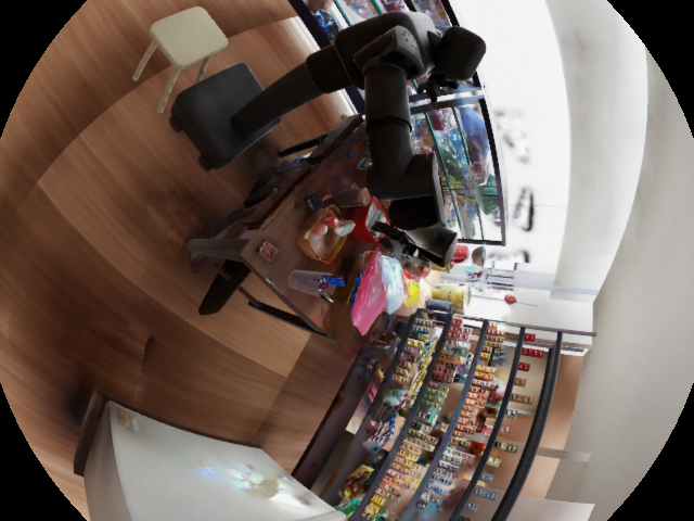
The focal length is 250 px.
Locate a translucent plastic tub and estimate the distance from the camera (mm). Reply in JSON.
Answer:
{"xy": [306, 278], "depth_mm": 714}

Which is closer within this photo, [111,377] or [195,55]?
[195,55]

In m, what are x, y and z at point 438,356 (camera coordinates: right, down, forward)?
(0.784, 0.821, 1.966)

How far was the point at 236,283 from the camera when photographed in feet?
3.769

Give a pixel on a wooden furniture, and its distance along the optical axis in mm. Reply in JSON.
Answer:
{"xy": [292, 180], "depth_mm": 822}

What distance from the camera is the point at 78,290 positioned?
0.692 m

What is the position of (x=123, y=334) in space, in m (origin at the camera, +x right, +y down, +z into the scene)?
(-1.114, 0.370, 0.873)

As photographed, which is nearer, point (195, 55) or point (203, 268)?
point (195, 55)

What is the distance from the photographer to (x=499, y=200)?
191.0cm

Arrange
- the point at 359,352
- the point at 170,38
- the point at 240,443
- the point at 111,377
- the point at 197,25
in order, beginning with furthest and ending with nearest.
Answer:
the point at 359,352, the point at 240,443, the point at 111,377, the point at 197,25, the point at 170,38

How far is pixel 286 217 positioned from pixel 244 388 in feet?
4.243

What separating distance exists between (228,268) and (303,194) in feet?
2.544

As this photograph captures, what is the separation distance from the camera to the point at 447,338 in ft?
6.894

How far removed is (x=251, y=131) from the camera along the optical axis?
1019 mm

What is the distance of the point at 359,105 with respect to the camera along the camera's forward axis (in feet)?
5.992

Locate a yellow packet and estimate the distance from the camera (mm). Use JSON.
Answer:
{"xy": [409, 299], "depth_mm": 807}

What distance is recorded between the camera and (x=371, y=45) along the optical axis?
39.8 centimetres

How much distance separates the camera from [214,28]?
0.663m

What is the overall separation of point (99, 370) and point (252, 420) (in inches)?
43.24

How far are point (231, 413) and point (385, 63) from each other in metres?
1.897

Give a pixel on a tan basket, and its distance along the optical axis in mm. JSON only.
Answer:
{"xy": [308, 227], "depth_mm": 757}
